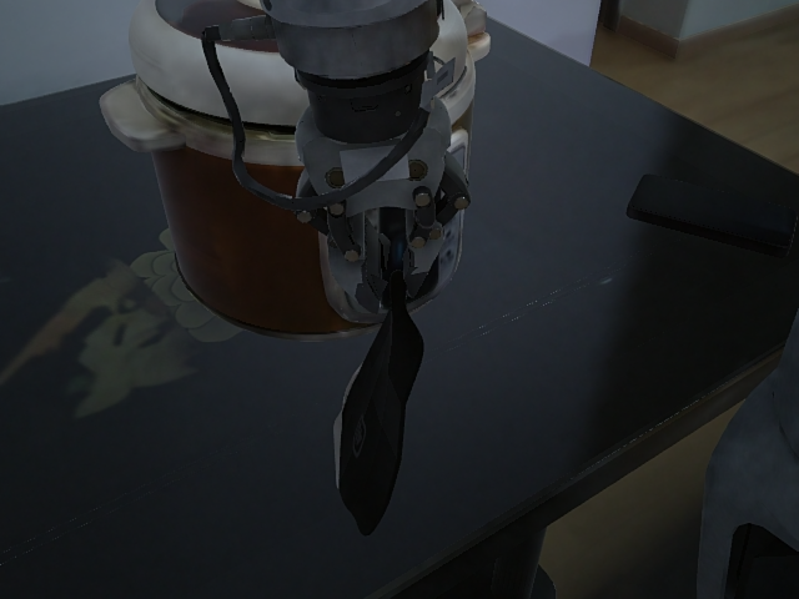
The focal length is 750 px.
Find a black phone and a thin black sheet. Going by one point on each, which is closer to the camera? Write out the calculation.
Black phone: at (696, 220), depth ≈ 79.4 cm
Thin black sheet: at (380, 417), depth ≈ 47.1 cm
Compare the depths: 47.1 < 79.4
Closer to the camera: thin black sheet
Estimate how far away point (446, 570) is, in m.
0.539
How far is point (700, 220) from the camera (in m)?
0.794
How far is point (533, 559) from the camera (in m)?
1.096
